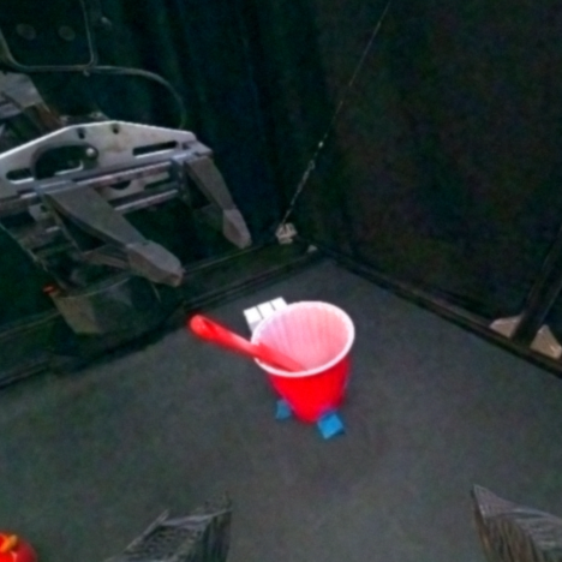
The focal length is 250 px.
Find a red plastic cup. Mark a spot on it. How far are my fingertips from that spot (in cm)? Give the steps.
Where the fingertips would meet: at (349, 501), depth ≈ 6.9 cm
Red plastic cup: at (317, 329), depth ≈ 29.2 cm
Ahead = object depth - fingertip depth = 29.2 - 6.9 = 22.3 cm
Right of the fingertips ≈ -0.9 cm
Down from the fingertips ≈ -1.8 cm
Distance = √(ahead² + right² + down²) = √(22.3² + (-0.9)² + (-1.8)²) = 22.4 cm
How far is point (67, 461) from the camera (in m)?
0.27
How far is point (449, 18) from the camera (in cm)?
26.1
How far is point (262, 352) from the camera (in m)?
0.20
